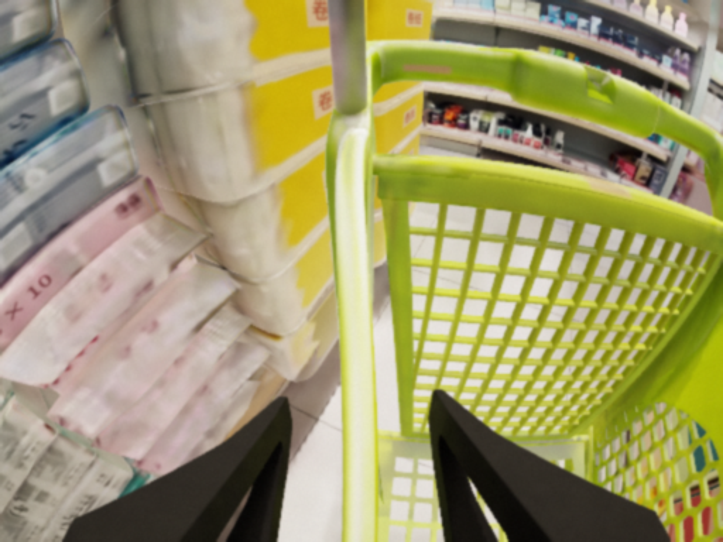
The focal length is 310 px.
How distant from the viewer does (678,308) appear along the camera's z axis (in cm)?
18.2

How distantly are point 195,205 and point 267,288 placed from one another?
0.148m

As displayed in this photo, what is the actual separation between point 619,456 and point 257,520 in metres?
0.395

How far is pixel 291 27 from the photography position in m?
0.264

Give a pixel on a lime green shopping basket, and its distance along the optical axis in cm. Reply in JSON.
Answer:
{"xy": [694, 353], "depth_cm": 16.8}

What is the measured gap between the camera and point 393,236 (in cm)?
19.2

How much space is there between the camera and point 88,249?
237 millimetres

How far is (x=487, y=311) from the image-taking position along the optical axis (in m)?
0.215

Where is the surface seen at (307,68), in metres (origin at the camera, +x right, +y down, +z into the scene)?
(-0.066, -0.245, 0.322)

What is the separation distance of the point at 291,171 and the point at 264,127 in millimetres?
82

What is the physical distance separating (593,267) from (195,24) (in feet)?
1.196

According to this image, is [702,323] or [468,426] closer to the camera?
[468,426]

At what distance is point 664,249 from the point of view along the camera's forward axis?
0.522ft

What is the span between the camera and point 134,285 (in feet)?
0.930

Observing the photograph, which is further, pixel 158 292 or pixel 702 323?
pixel 158 292

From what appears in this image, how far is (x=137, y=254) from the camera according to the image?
287mm

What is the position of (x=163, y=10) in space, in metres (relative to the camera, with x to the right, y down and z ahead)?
(-0.174, -0.228, 0.168)

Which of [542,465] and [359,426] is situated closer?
[542,465]
